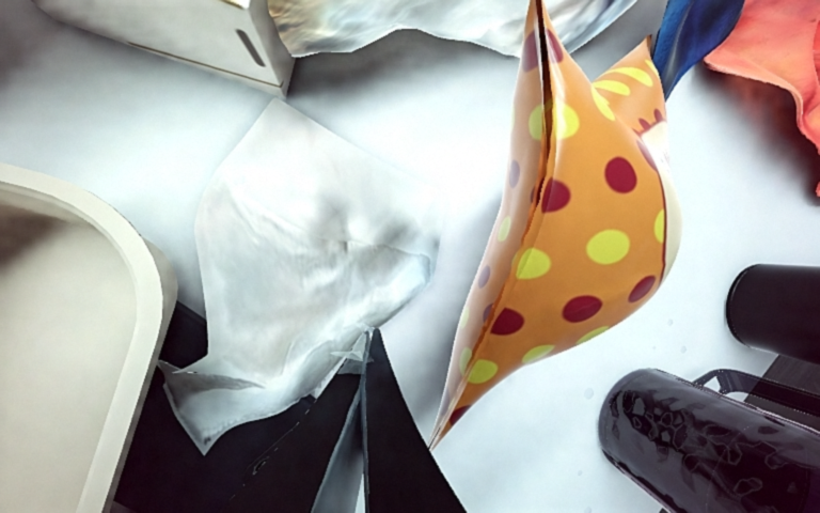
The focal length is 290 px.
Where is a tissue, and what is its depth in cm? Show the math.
Location: (356, 248)
Endpoints: (199, 448), (365, 151)
Span in the image = √((365 - 199)² + (448 - 151)²) = 340 px
Actual span ≈ 16.0 cm
Distance = focal length · actual span / span in the image = 290 · 16.0 / 340 = 13.6 cm
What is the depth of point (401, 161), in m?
0.162
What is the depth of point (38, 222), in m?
0.118
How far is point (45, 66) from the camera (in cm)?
12.7
